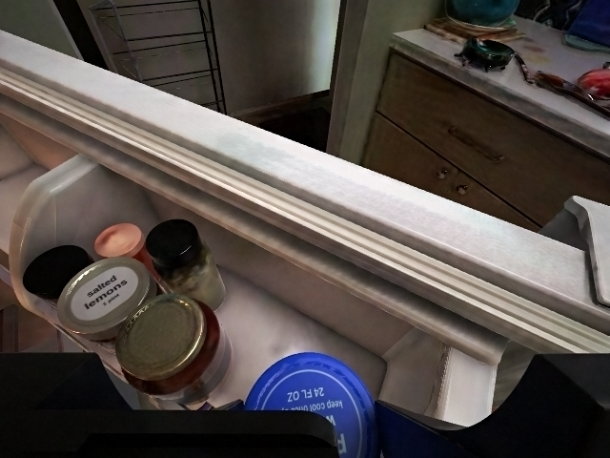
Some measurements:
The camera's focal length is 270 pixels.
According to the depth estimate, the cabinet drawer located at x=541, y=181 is 676 mm from the camera.
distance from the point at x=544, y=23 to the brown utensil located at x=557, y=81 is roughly 620 mm
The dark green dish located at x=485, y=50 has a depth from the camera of 744 mm.
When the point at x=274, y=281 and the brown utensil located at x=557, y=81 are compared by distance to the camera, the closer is the point at x=274, y=281.
